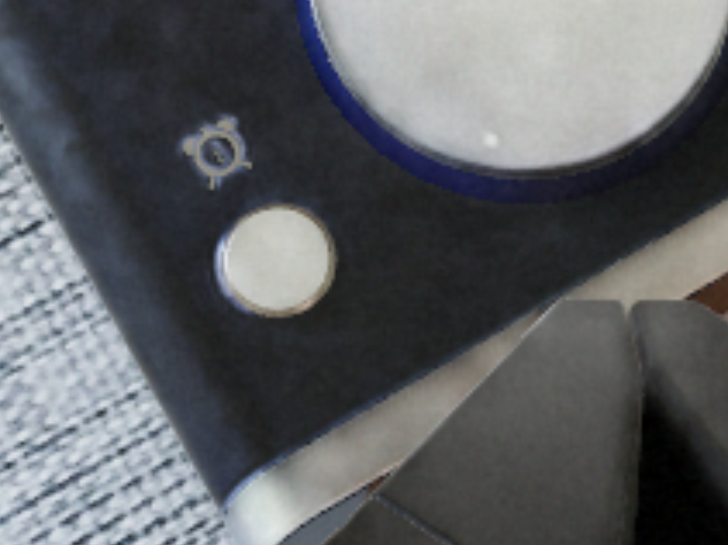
depth from camera for the surface at (481, 246)
(in cm) 16.2 cm, roughly.
What's the as-the-crow-flies distance from the surface at (257, 484) to the surface at (46, 167) (cm)? About 3.6 cm, straight-line.
What's the spatial distance between the surface at (436, 205) and the surface at (105, 332) (cm)? I'd say 7.6 cm.
Assess if the surface at (595, 443) is at a larger distance from the camera than the surface at (436, 205). Nope.
Find the depth of the surface at (257, 484). (in cm) 16.1 cm.
In terms of depth, which comes first from the camera: the surface at (105, 332) or the surface at (46, 167)? I'd say the surface at (46, 167).
What's the distance between the surface at (481, 246) and the surface at (595, 443) (cm)? About 8.0 cm apart.
